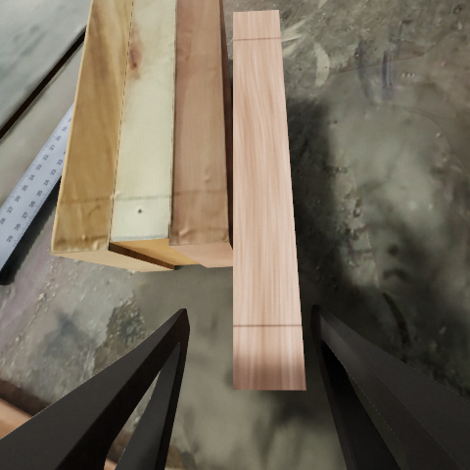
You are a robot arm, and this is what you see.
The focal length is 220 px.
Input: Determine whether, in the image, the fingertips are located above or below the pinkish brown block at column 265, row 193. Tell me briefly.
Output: In the image, the fingertips are below the pinkish brown block at column 265, row 193.
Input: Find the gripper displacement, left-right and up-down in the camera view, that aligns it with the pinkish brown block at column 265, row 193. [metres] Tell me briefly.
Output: That's 0.006 m right and 0.058 m up.
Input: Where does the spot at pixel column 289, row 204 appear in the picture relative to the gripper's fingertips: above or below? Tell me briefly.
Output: The spot at pixel column 289, row 204 appears above the gripper's fingertips in the picture.
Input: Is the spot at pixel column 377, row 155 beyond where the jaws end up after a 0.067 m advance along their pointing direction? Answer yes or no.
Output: yes
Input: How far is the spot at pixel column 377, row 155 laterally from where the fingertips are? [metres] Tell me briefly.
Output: Probably 0.108 m right.
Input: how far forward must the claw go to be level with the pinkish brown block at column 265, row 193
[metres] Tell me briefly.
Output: Still 0.009 m.
